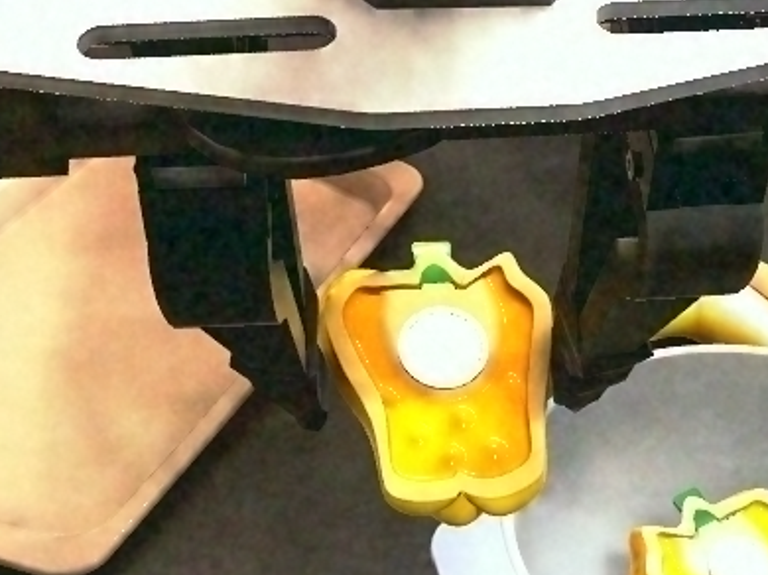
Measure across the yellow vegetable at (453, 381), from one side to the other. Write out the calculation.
Actual size ≈ 4.2 cm
Opposite edges: (360, 421), (551, 341)
Apparent size = √((551 - 360)² + (421 - 341)²) = 207 px
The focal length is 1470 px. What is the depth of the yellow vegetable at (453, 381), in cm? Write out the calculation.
Distance = focal length × actual size / apparent size = 1470 × 4.2 / 207 = 29.8 cm
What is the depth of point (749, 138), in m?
0.225
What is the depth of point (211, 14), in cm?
20.6
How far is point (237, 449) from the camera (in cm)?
44.1
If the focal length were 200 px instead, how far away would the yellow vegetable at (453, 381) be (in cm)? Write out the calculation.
Distance = focal length × actual size / apparent size = 200 × 4.2 / 207 = 4.1 cm
